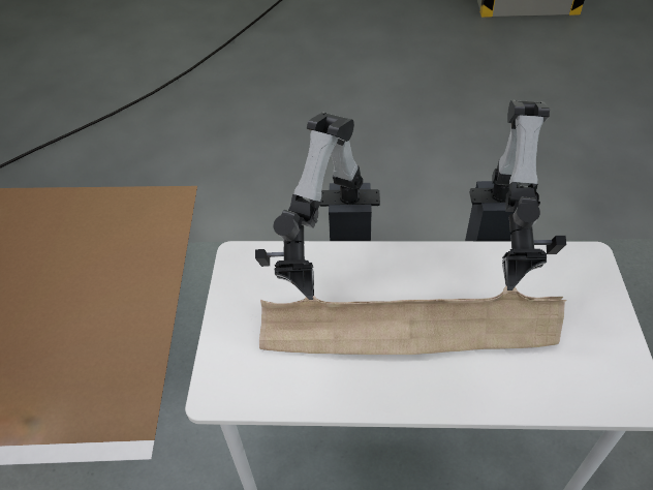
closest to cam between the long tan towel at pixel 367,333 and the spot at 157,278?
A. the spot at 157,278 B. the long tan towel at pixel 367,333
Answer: B
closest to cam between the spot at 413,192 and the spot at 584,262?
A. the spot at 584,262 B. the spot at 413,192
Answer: A
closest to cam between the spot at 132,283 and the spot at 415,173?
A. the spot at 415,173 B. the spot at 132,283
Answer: B
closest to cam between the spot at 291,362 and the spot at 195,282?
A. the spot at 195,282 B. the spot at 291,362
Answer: B
